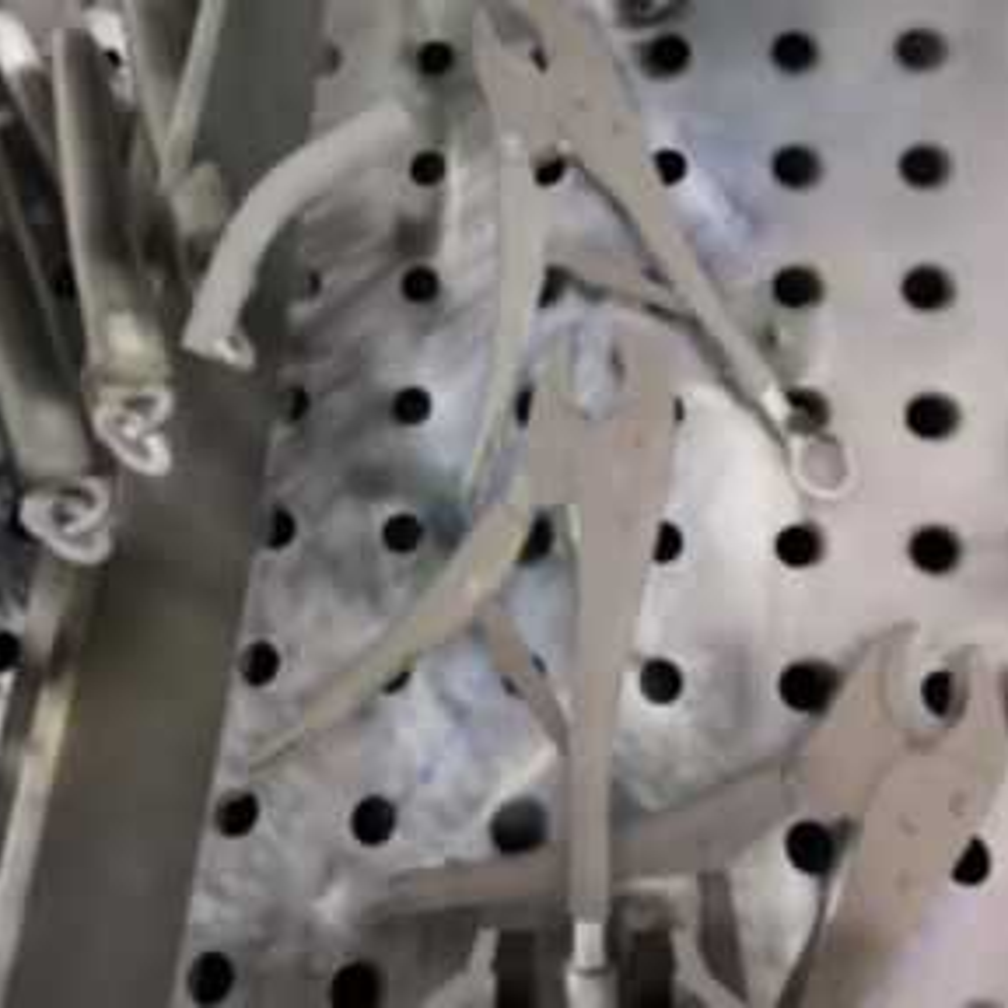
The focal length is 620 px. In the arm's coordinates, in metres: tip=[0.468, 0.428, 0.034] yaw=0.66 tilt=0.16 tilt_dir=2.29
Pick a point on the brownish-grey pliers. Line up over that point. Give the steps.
Brownish-grey pliers: at (859, 782)
Going straight down, the gripper lands at: (584, 907)
Gap right in the image ≈ 0.090 m
Gap up in the image ≈ 0.031 m
Image right, in the arm's axes = (cos(yaw), sin(yaw)) = (cos(0.66), sin(0.66)) = (0.790, 0.613)
Image up, in the arm's axes = (-sin(yaw), cos(yaw)) = (-0.613, 0.790)
Move = gap right × image right + gap up × image up = 0.090 × (0.790, 0.613) + 0.031 × (-0.613, 0.790) = (0.052, 0.080) m
Target = tip + move = (0.468, 0.428) + (0.052, 0.080) = (0.520, 0.508) m
Length of the move = √(0.052² + 0.080²) = 0.095 m
Lined up before moving (within 0.02 m)? 0.095 ≥ 0.02, so no
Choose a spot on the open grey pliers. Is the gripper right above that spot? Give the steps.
Open grey pliers: at (603, 470)
Going straight down, the gripper lands at: (584, 907)
Gap right in the image ≈ 0.007 m
Gap up in the image ≈ 0.134 m
Image right, in the arm's axes = (cos(yaw), sin(yaw)) = (cos(0.66), sin(0.66)) = (0.790, 0.613)
Image up, in the arm's axes = (-sin(yaw), cos(yaw)) = (-0.613, 0.790)
Move = gap right × image right + gap up × image up = 0.007 × (0.790, 0.613) + 0.134 × (-0.613, 0.790) = (-0.077, 0.110) m
Target = tip + move = (0.468, 0.428) + (-0.077, 0.110) = (0.391, 0.538) m
Length of the move = √((-0.077)² + 0.110²) = 0.134 m
Lined up (within 0.02 m)? 0.134 ≥ 0.02, so no
